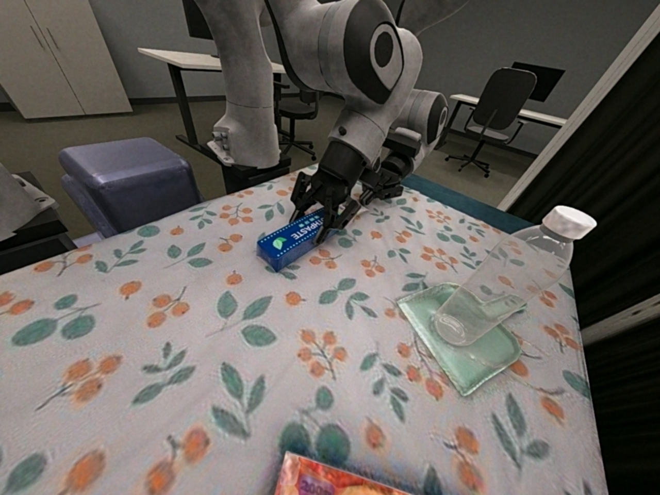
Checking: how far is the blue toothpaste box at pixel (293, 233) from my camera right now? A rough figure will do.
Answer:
About 38 cm.
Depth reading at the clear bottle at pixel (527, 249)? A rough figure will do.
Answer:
Its depth is about 20 cm.
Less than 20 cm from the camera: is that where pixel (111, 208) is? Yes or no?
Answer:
no
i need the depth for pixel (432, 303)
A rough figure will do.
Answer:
Its depth is about 36 cm.
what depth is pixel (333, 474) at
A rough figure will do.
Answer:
18 cm, roughly.
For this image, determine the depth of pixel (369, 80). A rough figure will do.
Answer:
It's about 28 cm away.
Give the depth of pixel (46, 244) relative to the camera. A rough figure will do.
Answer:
Maybe 34 cm.
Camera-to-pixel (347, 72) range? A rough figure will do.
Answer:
Roughly 27 cm.
